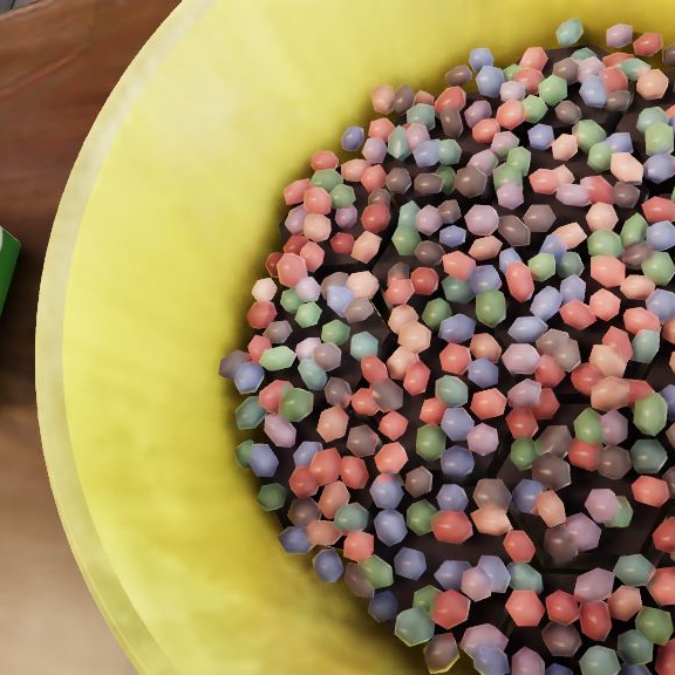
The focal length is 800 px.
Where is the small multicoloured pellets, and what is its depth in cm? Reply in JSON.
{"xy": [336, 482], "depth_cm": 14.5}
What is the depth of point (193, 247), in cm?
16.1
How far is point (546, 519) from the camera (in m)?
0.132
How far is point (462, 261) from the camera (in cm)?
15.2
